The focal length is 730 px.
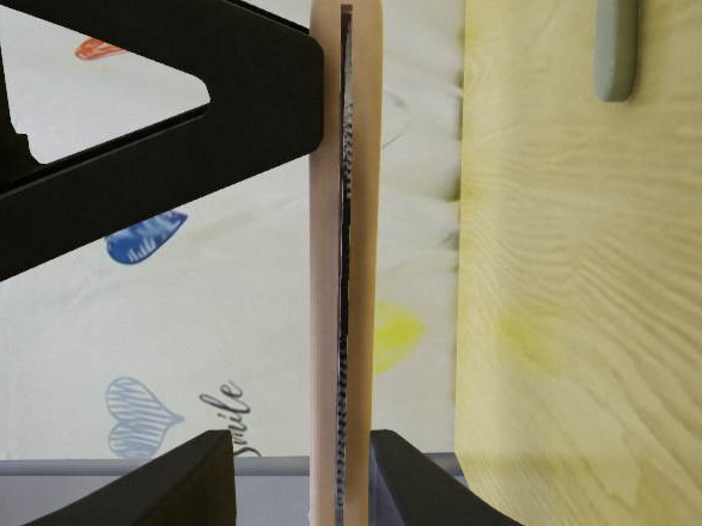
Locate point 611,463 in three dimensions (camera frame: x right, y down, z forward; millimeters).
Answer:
(110, 84, 309)

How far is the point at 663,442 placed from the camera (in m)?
0.26

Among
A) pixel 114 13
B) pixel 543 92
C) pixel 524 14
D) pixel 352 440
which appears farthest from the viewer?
pixel 524 14

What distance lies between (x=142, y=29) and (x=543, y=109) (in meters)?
0.35

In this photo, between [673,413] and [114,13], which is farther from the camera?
[673,413]

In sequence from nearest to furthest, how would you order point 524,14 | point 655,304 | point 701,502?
point 701,502
point 655,304
point 524,14

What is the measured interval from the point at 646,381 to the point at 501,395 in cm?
24.5

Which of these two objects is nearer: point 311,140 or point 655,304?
point 311,140

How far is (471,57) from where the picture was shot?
2.079 feet

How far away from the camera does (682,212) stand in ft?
0.81

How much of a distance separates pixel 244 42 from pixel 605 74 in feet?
0.75

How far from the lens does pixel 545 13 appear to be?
0.41m

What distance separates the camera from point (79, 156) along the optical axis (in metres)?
0.13

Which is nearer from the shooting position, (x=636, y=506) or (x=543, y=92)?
(x=636, y=506)

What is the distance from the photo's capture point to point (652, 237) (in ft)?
0.89

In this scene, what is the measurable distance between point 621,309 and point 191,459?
263 mm

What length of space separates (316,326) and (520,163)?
14.78 inches

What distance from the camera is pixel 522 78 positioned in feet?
1.51

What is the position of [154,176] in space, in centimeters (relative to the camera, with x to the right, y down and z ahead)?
(-2.6, -1.1, 9.6)

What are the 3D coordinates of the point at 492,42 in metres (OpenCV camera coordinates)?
(0.106, -0.166, 0.551)

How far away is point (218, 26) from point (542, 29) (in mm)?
362

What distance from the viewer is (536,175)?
0.43 metres

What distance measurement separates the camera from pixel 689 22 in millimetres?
243
